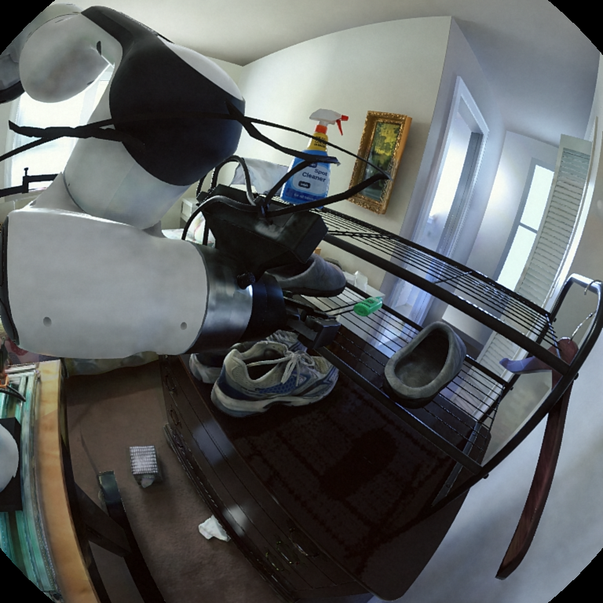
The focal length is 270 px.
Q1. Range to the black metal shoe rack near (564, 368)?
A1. 17.1 centimetres.

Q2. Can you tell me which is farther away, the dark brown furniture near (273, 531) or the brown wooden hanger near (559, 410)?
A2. The dark brown furniture.

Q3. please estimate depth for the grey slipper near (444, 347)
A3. 48.2 centimetres.

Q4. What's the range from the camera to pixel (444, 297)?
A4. 27.0 centimetres.

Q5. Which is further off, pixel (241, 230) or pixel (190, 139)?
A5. Pixel (241, 230).

